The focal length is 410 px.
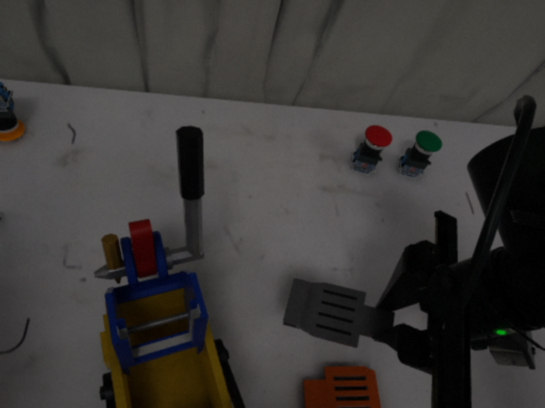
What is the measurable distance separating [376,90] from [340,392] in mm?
503

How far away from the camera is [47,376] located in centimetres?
40.1

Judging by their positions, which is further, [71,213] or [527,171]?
[71,213]

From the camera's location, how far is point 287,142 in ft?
2.149

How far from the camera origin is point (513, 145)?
0.179 metres

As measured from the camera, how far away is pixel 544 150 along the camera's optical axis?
24.5 centimetres

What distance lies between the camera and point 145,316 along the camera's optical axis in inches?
14.91

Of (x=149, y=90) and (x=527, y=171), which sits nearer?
(x=527, y=171)

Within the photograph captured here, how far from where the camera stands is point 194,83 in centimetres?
66.9

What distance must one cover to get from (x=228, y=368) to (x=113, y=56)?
501mm

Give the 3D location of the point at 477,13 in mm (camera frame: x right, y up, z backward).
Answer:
(309, 288, -611)

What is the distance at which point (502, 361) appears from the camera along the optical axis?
341 mm

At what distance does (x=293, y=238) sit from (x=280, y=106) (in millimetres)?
264

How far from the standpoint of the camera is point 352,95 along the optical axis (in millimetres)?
718

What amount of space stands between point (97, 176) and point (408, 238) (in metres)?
0.444

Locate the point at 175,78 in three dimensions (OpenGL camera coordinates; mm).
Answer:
(-158, 204, -656)

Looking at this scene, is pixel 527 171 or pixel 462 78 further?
pixel 462 78
